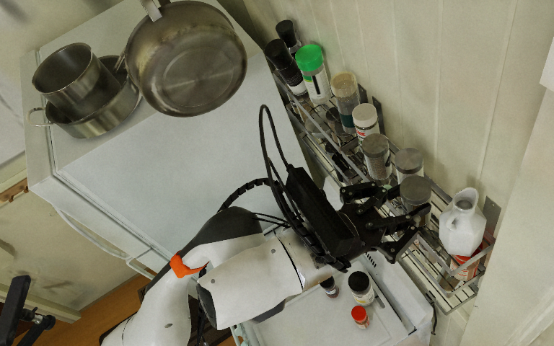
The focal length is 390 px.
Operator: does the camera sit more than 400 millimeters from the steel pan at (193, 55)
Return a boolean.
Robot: true
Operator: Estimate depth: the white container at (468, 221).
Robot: I'd estimate 541 millimeters.
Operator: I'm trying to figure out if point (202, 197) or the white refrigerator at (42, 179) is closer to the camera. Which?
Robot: Looks like the white refrigerator at (42, 179).
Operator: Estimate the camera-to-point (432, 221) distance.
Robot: 791 millimeters, roughly.
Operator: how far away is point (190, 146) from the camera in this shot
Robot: It's 1191 millimeters away.
